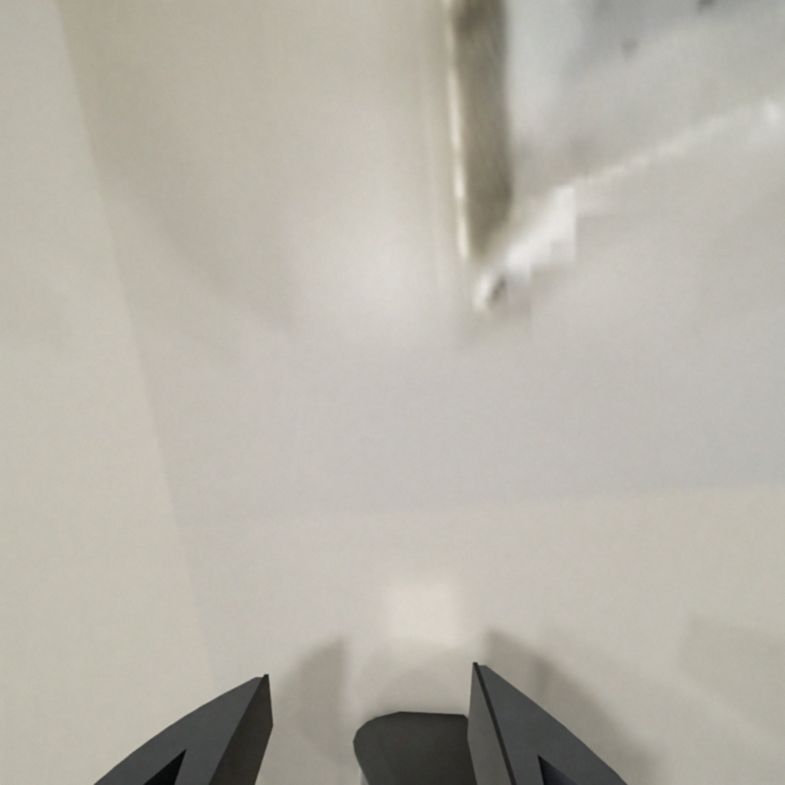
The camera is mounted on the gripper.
The horizontal offset in the image from the tool tip to the spot at (428, 748) is 11mm to the right.
Along the tool axis, the spot at (428, 748) sits beyond the tool tip by 36mm.
In the gripper's forward direction, the gap from the tips to the spot at (367, 778) measures 28mm.
Getting the TCP in line with the spot at (367, 778) takes 2mm to the left and 55mm down.
Depth-wise, along the approach, the spot at (374, 753) lies in front of the fingers by 34mm.
